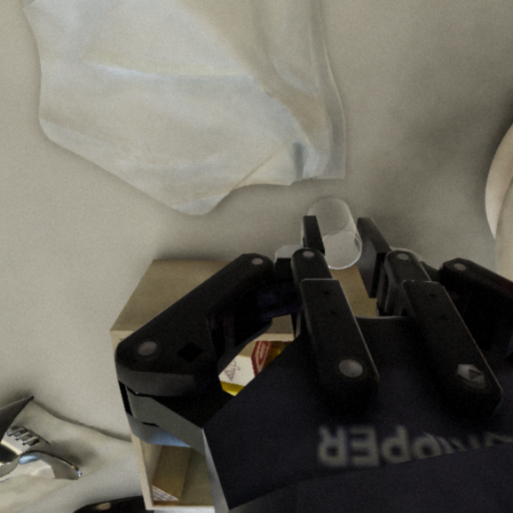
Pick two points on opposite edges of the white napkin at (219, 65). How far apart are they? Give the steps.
Real size ≈ 13.2 cm
Edges: (40, 93), (325, 49)
Size in pixels = √((325 − 40)² + (93 − 49)²) = 288 px
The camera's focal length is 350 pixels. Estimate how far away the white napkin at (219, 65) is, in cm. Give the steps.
Depth = focal length × real size / size in pixels = 350 × 13.2 / 288 = 16.0 cm
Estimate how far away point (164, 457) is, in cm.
21.3
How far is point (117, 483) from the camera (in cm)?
29.0
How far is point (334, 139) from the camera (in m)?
0.177
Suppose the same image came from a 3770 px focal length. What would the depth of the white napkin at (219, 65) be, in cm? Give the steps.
Depth = focal length × real size / size in pixels = 3770 × 13.2 / 288 = 172.8 cm
